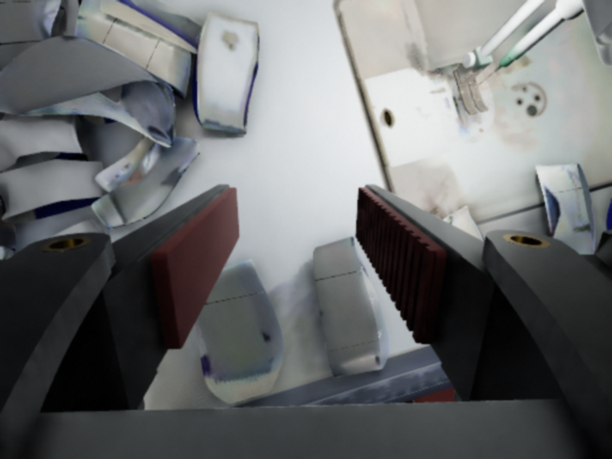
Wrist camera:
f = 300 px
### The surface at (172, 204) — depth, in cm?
Looks like 21.8 cm.

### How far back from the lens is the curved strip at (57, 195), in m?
Estimated at 0.190 m.

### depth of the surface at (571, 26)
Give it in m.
Estimated at 0.235 m.

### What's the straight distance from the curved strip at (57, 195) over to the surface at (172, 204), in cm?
approx 6.6 cm

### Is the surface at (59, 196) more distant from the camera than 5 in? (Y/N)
Y

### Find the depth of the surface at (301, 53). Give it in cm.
Roughly 22.7 cm from the viewpoint.

